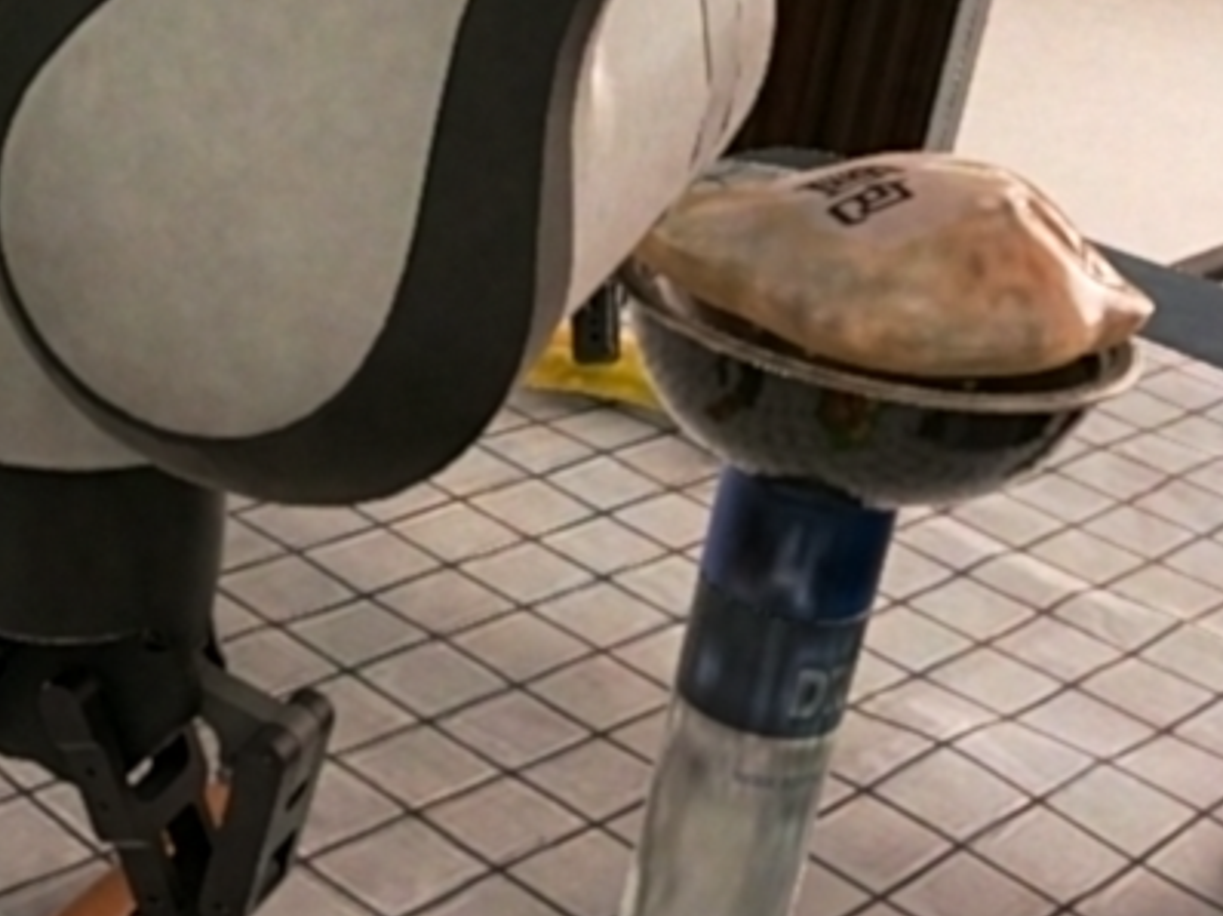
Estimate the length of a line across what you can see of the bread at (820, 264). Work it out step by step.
True size ≈ 11.1 cm
Endpoints: (646, 264), (1106, 264)
Size in the image = 1106 − 646 = 460 px
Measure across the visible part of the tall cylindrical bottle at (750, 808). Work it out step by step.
True size ≈ 4.6 cm
Endpoints: (648, 783), (814, 825)
Size in the image = √((814 − 648)² + (825 − 783)²) = 171 px
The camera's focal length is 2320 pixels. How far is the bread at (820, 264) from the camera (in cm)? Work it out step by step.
Depth = focal length × true size ÷ size in the image = 2320 × 11.1 ÷ 460 = 56.0 cm
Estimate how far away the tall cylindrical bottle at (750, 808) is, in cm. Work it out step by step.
Depth = focal length × true size ÷ size in the image = 2320 × 4.6 ÷ 171 = 62.4 cm
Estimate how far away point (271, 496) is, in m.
0.368
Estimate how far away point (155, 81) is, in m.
0.326
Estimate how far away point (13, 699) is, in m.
0.550
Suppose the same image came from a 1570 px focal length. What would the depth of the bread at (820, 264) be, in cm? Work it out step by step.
Depth = focal length × true size ÷ size in the image = 1570 × 11.1 ÷ 460 = 37.9 cm
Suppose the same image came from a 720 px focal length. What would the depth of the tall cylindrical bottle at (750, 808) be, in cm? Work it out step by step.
Depth = focal length × true size ÷ size in the image = 720 × 4.6 ÷ 171 = 19.4 cm
